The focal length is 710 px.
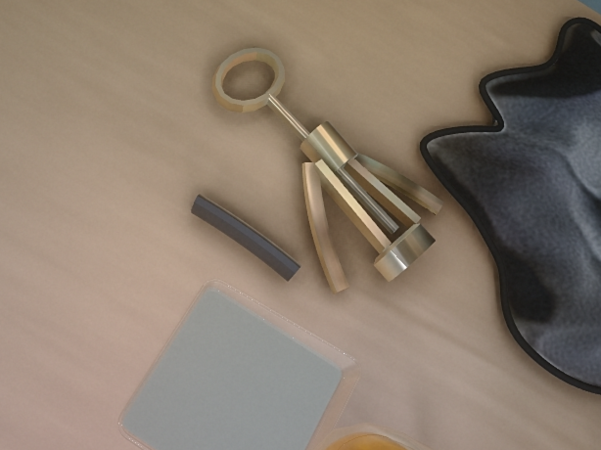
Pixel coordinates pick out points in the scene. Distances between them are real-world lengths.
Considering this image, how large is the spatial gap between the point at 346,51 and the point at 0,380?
0.275m

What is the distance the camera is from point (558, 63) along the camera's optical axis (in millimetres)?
477

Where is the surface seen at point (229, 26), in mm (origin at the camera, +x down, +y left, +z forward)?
(-122, 44, 432)

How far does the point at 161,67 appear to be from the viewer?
1.351ft

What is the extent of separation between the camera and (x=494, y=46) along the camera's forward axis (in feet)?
1.561

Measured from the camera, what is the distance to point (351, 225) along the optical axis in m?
0.407

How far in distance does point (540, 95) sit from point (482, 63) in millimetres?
44

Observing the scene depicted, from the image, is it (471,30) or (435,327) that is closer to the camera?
(435,327)

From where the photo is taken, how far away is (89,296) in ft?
1.178

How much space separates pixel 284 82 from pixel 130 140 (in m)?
0.100

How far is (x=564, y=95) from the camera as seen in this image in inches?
17.90

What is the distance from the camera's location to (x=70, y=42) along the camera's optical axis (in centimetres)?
40.3

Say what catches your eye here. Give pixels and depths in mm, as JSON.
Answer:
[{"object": "flat square", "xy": [264, 377], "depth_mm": 364}]

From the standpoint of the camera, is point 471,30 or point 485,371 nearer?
point 485,371

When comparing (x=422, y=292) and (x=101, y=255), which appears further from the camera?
(x=422, y=292)

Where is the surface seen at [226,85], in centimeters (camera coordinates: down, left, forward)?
(-8.3, 4.4, 41.8)

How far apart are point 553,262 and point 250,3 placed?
24.1cm

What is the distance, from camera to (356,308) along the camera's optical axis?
0.391 m
